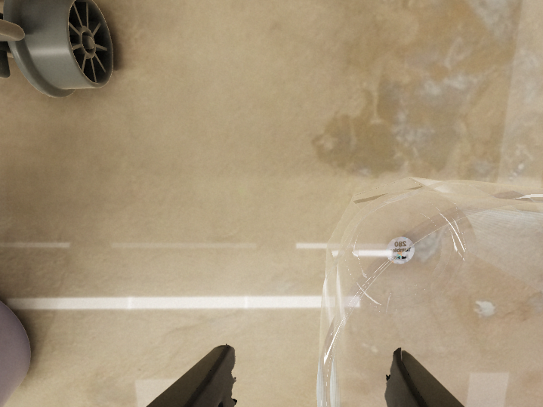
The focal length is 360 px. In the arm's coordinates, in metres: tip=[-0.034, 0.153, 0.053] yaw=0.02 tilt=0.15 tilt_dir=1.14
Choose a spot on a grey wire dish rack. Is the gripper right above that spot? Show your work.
Grey wire dish rack: at (69, 40)
Where the gripper would land: (304, 260)
Error right in the picture ~ -0.071 m
Error up in the picture ~ 0.080 m
Picture right, in the arm's axes = (cos(yaw), sin(yaw)) = (cos(0.02), sin(0.02)) = (1.000, 0.020)
Picture up, in the arm's axes = (-sin(yaw), cos(yaw)) = (-0.020, 1.000)
Move = error right * picture right + error up * picture up = -0.071 * (1.000, 0.020) + 0.080 * (-0.020, 1.000) = (-0.073, 0.079) m
Goal = tip + move = (-0.034, 0.153) + (-0.073, 0.079) = (-0.107, 0.232) m
Distance to move = sqrt((-0.073)**2 + 0.079**2) = 0.108 m
Lined up (within 0.02 m)? 0.108 >= 0.02, so no
